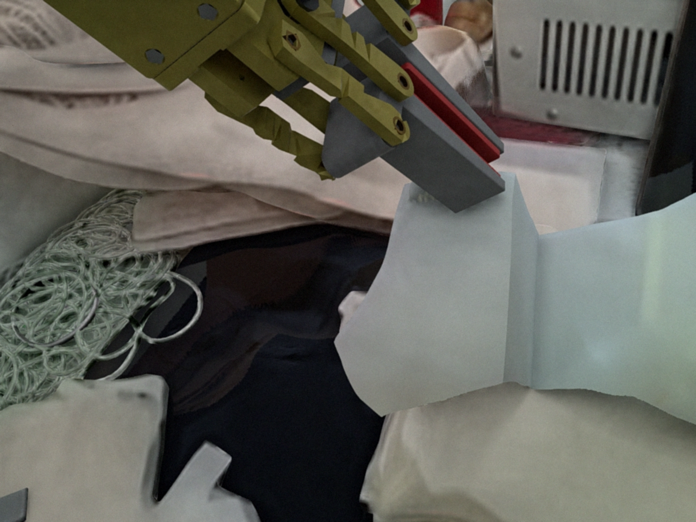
Tell me the distance from the viewpoint to the spot at pixel (268, 342). Measure in centimeters.

42.5 centimeters

Estimate the camera's range to the spot at pixel (218, 244). Measure in centimeters.

49.2 centimeters

The spot at pixel (572, 263) and the spot at pixel (98, 232): which is further from the camera?

the spot at pixel (98, 232)

Calculate the distance from the spot at pixel (268, 342) to the spot at pixel (98, 232). Measure in centimeters.

15.0 centimeters

How far from the camera would you say the spot at pixel (576, 354) is? Measure in centimeters.

35.2 centimeters

